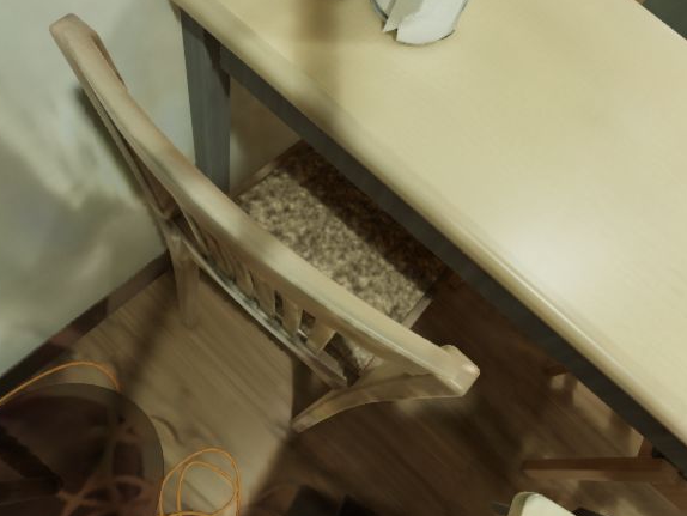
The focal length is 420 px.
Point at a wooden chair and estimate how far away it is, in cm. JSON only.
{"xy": [351, 279], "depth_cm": 81.5}
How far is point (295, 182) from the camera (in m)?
0.869
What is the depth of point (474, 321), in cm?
137.4
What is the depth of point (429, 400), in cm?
123.2
